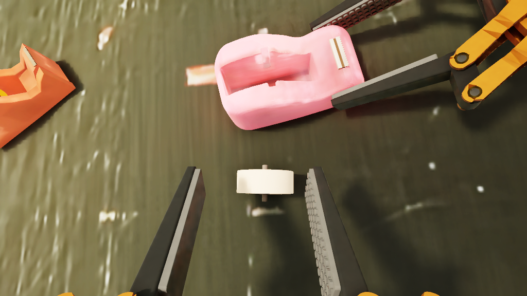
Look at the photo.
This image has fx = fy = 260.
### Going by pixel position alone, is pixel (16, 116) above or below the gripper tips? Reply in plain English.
In the camera image, pixel (16, 116) is above the gripper tips.

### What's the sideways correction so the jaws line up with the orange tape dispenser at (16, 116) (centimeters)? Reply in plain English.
Lining my fingers up with the orange tape dispenser at (16, 116) takes a sideways move of 20 cm to the left.

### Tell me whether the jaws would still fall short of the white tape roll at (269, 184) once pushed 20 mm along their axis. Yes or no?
no

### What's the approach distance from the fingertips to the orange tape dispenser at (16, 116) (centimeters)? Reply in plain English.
The along-axis distance from the fingertips to the orange tape dispenser at (16, 116) works out to 8 cm.

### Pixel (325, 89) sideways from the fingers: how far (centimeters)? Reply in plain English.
The lateral move that lines the hand up with pixel (325, 89) is 5 cm to the right.

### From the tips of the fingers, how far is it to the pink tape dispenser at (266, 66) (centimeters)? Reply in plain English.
The gap between the jaw tips and the pink tape dispenser at (266, 66) is about 9 cm.

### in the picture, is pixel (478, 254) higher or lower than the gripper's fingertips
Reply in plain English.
In the picture, pixel (478, 254) appears lower than the gripper's fingertips.

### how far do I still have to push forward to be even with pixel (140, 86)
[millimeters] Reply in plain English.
Pixel (140, 86) lies ahead of the gripper tips, along the gripper axis, by 108 mm.

